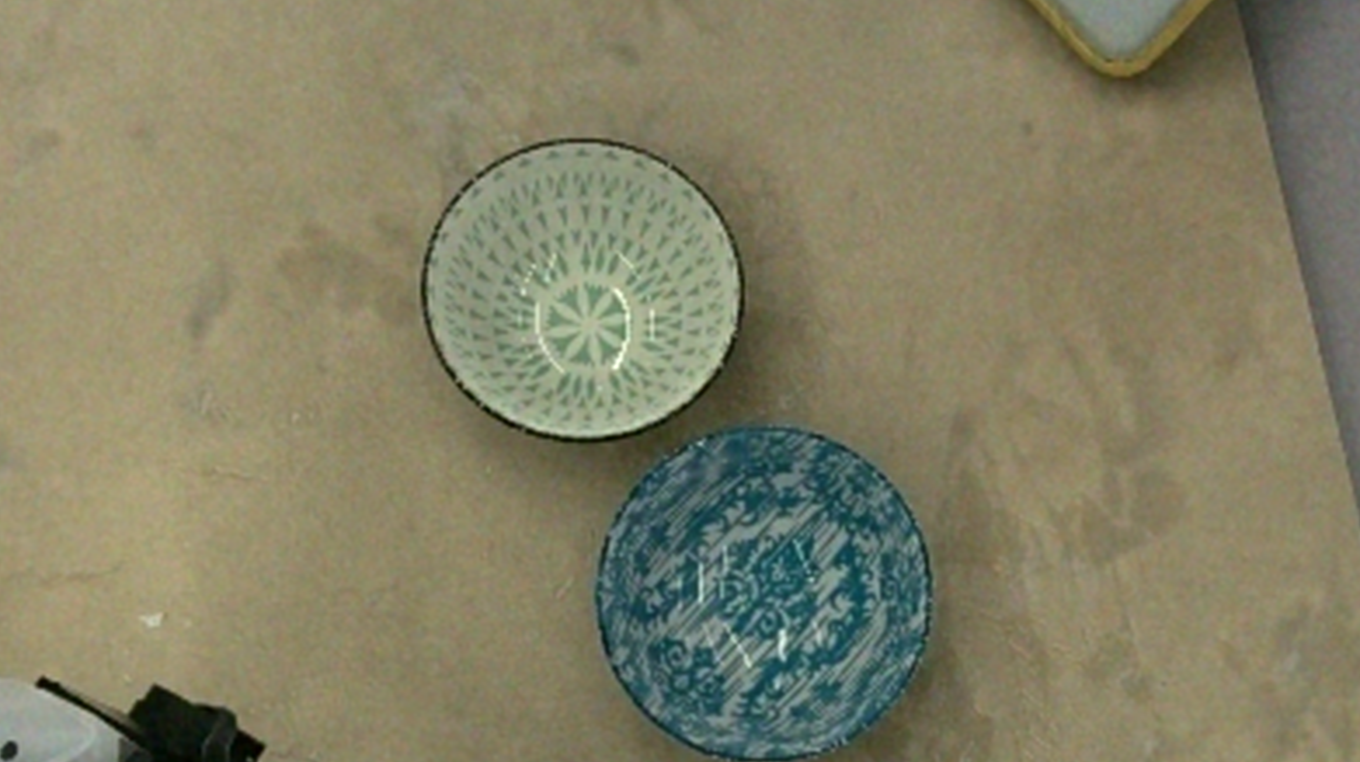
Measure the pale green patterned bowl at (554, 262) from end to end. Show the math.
Actual size ≈ 11.8 cm
Opposite edges: (420, 290), (744, 290)
Size in pixels = 744 − 420 = 324 px
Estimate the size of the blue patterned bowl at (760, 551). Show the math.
Actual size ≈ 11.9 cm
Opposite edges: (612, 671), (914, 520)
Size in pixels = √((914 − 612)² + (671 − 520)²) = 338 px
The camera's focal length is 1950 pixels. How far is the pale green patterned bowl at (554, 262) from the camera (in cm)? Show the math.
Depth = focal length × actual size ÷ size in pixels = 1950 × 11.8 ÷ 324 = 71.0 cm
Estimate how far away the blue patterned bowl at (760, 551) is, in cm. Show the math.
Depth = focal length × actual size ÷ size in pixels = 1950 × 11.9 ÷ 338 = 68.7 cm
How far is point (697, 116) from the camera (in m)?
0.805
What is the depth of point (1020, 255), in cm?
81.0
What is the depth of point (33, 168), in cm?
76.2
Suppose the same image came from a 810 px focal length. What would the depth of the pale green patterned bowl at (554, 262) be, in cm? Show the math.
Depth = focal length × actual size ÷ size in pixels = 810 × 11.8 ÷ 324 = 29.5 cm
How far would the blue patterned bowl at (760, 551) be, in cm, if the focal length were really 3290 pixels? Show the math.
Depth = focal length × actual size ÷ size in pixels = 3290 × 11.9 ÷ 338 = 115.8 cm
